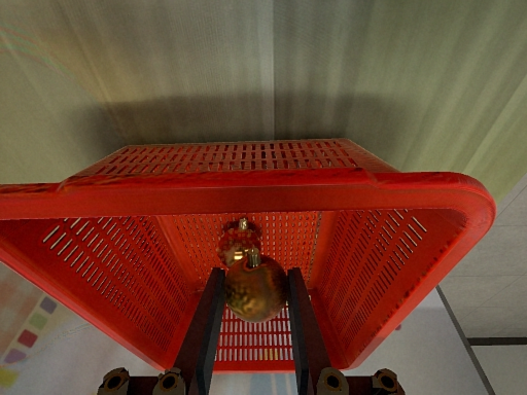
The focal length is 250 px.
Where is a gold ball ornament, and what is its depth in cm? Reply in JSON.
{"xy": [253, 276], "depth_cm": 13.5}
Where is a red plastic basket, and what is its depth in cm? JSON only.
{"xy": [366, 286], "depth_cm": 24.2}
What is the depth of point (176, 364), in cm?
9.6
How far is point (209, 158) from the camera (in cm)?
18.0
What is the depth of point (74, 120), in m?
0.21
